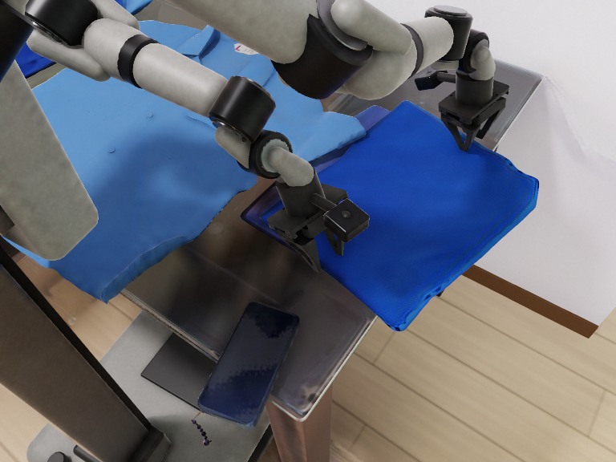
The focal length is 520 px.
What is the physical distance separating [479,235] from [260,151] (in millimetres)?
376

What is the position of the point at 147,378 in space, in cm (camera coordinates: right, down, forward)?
(-40.0, 37.0, 129.2)

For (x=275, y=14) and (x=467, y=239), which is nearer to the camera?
(x=275, y=14)

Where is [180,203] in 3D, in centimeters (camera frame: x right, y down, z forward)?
(-21.7, -4.7, 88.3)

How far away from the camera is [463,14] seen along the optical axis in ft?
2.212

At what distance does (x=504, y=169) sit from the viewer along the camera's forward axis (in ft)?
2.848

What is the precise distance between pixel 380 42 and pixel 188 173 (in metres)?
0.523

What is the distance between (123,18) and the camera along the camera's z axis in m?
0.668

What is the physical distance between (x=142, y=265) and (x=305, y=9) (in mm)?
480

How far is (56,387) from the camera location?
2.602 ft

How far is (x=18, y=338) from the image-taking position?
2.250 feet

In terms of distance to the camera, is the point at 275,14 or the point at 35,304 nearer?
the point at 275,14

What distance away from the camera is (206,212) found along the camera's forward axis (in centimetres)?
86.3

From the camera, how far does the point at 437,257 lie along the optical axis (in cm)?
77.0

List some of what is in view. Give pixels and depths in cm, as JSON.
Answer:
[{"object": "dark blue phone", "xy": [236, 366], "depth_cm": 68.8}]

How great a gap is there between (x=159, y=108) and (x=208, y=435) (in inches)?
29.40

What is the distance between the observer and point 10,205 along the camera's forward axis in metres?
0.570

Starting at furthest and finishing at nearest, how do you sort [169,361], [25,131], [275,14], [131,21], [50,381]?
[169,361] → [50,381] → [131,21] → [25,131] → [275,14]
